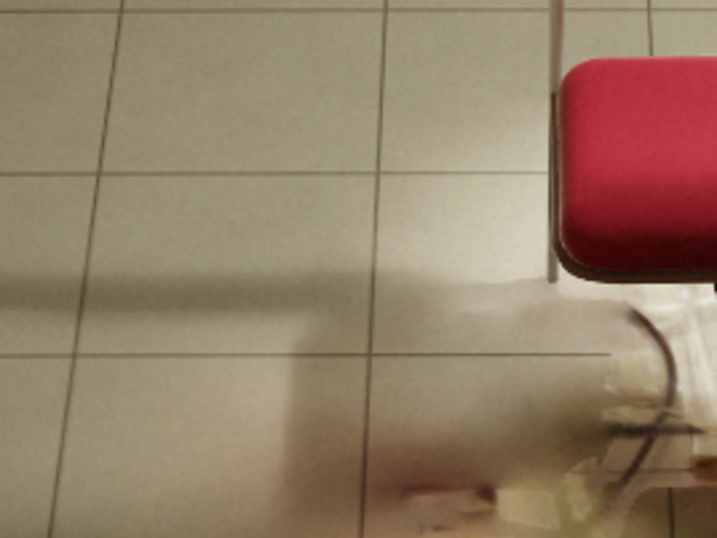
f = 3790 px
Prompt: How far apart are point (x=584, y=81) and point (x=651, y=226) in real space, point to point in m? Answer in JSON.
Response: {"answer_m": 0.30}

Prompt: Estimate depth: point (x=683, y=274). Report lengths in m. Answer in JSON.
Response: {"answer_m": 4.65}

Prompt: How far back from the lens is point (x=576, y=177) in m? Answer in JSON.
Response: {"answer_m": 4.71}

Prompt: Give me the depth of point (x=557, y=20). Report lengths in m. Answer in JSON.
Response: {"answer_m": 4.90}

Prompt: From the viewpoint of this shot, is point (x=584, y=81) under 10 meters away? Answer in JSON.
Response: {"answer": true}

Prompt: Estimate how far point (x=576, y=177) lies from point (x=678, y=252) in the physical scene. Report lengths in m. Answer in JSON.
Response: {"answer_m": 0.17}

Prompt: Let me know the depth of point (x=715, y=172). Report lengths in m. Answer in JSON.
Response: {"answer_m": 4.70}

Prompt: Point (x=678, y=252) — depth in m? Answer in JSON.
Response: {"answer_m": 4.63}

